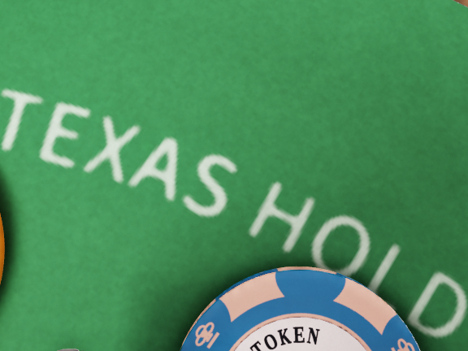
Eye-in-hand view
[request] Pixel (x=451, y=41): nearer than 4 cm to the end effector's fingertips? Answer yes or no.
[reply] no
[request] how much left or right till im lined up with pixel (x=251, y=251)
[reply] For pixel (x=251, y=251): 0.7 cm to the left.
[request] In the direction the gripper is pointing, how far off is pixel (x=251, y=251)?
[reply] 2.2 cm or so.
